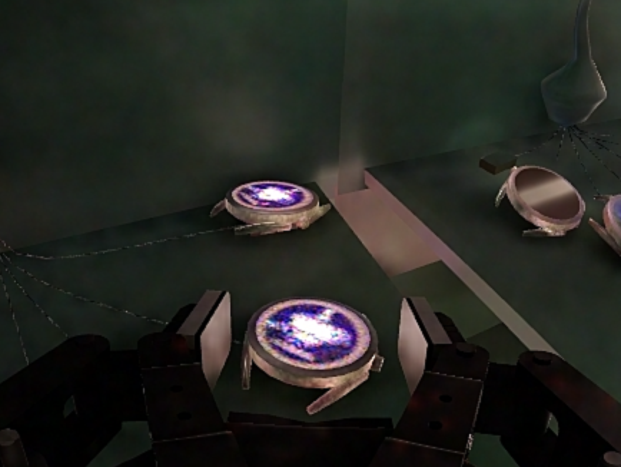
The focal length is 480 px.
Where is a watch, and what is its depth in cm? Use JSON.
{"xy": [322, 353], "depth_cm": 15.0}
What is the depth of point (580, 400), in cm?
8.2
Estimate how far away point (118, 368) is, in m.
0.10
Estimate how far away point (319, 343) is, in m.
0.15
